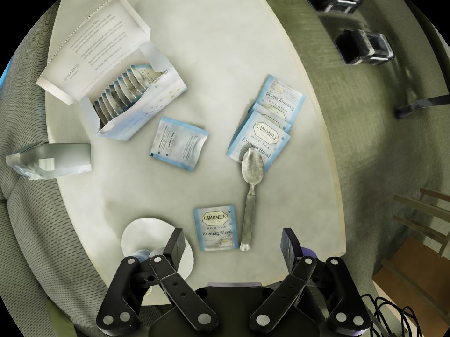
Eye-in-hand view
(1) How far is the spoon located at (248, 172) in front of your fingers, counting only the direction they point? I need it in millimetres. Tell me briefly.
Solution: About 111 mm along the axis.
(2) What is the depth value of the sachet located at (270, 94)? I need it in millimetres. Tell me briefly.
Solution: 238 mm or so.
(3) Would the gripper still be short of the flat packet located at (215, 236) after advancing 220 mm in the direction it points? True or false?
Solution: false
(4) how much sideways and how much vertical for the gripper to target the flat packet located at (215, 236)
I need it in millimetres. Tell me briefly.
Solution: 29 mm to the left and 76 mm down, roughly.
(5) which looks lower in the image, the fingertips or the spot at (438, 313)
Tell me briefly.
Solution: The spot at (438, 313) is lower in the image.
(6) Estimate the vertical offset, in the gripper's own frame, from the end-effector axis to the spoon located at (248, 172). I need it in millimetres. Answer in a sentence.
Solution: In the gripper's own frame, the vertical correction needed to align with the spoon located at (248, 172) is 26 mm up.
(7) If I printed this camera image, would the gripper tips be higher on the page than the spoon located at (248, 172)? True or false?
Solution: False.
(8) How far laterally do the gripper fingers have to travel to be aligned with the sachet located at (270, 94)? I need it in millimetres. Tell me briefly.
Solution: For the sachet located at (270, 94): 55 mm to the right.
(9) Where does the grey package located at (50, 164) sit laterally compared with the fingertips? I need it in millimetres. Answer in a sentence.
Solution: That's 263 mm to the left.
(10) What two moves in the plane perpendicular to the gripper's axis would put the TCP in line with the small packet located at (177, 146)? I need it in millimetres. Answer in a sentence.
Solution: The sideways and vertical offset from the gripper's axis to the small packet located at (177, 146) is 84 mm to the left and 66 mm up.
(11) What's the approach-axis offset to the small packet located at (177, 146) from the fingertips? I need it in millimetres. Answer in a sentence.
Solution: That'd be 117 mm.
